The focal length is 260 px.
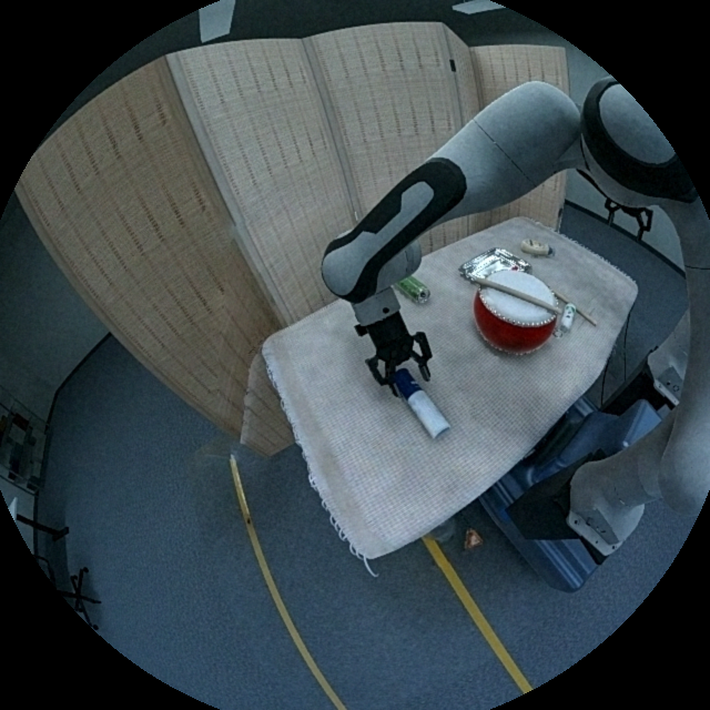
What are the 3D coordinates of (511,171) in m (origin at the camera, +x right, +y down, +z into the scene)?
(0.161, -0.189, 0.188)

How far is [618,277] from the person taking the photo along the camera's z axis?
65.3 centimetres

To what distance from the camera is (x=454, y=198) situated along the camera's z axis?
0.219 metres

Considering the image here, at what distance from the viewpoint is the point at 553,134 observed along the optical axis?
0.133 m

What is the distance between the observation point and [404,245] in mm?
285

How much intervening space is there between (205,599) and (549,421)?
71.81 inches

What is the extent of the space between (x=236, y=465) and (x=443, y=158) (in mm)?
1657

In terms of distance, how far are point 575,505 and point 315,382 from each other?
68.5cm

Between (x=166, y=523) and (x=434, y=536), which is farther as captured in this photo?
(x=166, y=523)

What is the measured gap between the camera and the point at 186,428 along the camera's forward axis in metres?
1.614

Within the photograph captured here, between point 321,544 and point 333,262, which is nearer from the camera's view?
point 333,262

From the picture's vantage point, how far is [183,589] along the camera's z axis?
868 mm

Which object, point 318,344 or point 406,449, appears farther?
point 318,344

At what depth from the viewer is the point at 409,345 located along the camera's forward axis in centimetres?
52.3

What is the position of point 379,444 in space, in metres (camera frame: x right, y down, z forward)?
(0.054, 0.195, 0.547)

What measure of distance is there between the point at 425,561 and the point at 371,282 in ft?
3.874

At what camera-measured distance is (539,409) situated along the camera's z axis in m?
0.491

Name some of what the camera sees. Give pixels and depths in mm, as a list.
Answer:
- green can (412, 284): 766 mm
- red drum (505, 330): 538 mm
- wooden drumstick (509, 292): 543 mm
